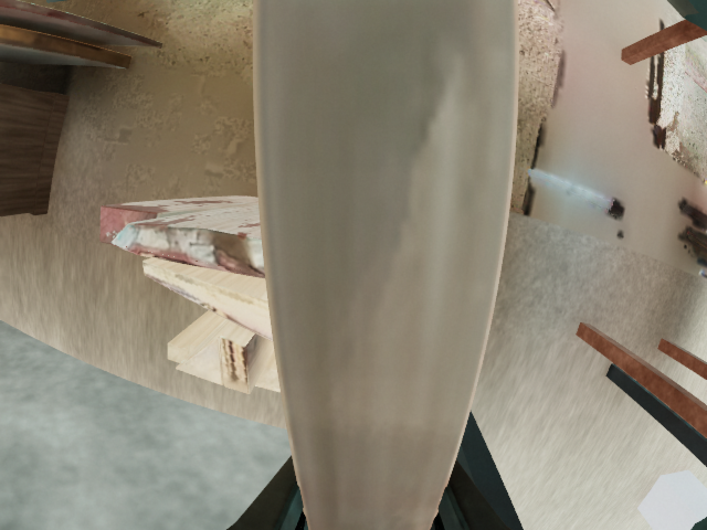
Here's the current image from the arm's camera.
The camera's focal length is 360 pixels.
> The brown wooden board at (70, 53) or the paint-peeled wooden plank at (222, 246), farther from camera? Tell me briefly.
My answer is the brown wooden board.
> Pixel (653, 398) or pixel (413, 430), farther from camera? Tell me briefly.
My answer is pixel (653, 398).
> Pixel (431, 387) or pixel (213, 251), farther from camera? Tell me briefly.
My answer is pixel (213, 251).
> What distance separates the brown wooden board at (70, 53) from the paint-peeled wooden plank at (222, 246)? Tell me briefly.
My estimate is 72.5 cm.
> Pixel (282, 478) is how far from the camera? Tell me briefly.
Looks like 7.4 cm.
